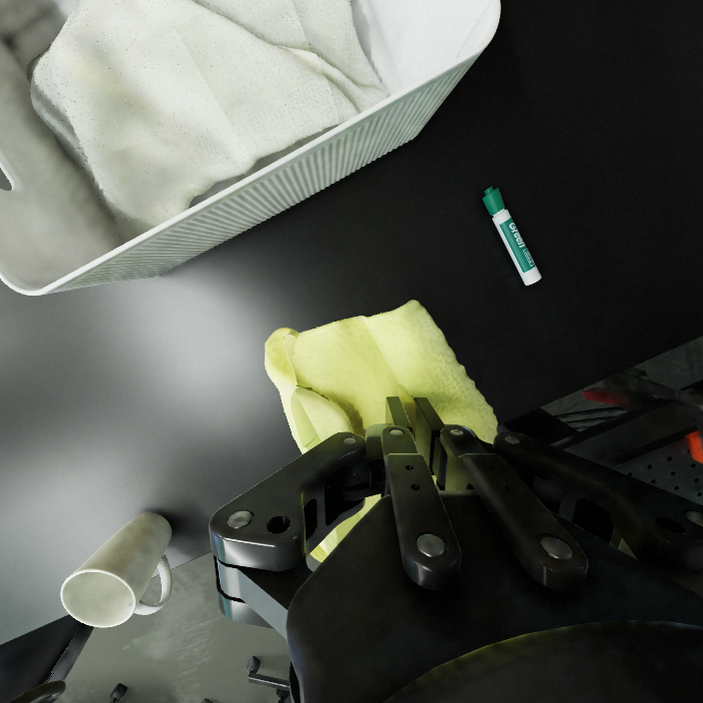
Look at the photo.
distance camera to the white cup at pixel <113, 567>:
14.2 inches
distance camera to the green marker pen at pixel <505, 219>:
14.8 inches
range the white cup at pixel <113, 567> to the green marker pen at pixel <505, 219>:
23.4 inches
